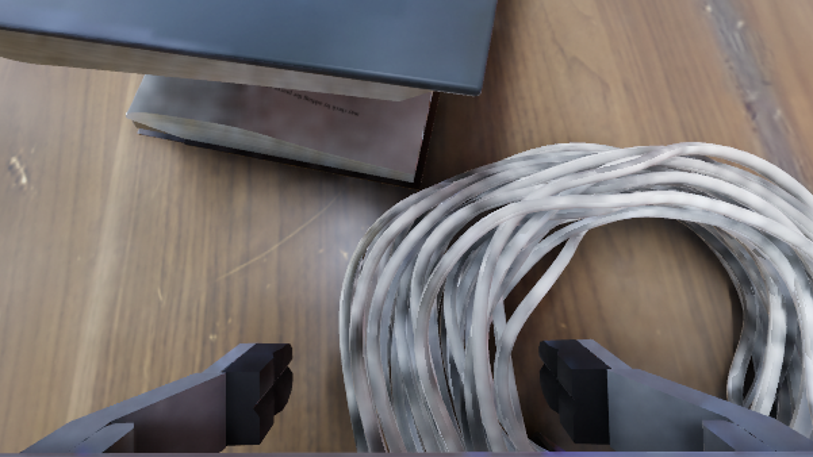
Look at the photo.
The spot at pixel (x=135, y=295): how do the jaws need to move on all three axes to get there?
A) right: 0.141 m / up: 0.004 m / forward: 0.048 m
B) left: 0.141 m / up: 0.004 m / forward: 0.048 m
B) left: 0.141 m / up: 0.004 m / forward: 0.048 m

For the fingertips to meet the spot at pixel (x=346, y=372), what sideways, vertical and forward/back shift is required?
A) right: 0.023 m / down: 0.008 m / forward: 0.008 m
B) left: 0.023 m / down: 0.008 m / forward: 0.008 m
B) left: 0.023 m / down: 0.008 m / forward: 0.008 m

Give the lateral move that would center the gripper on the coiled cable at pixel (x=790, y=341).
A) left: 0.143 m
B) right: 0.143 m
B) right: 0.143 m

What is the up/down distance the TCP must travel in the tool frame to align with the spot at pixel (x=440, y=195)?
A) down: 0.053 m
B) up: 0.053 m
B) up: 0.053 m

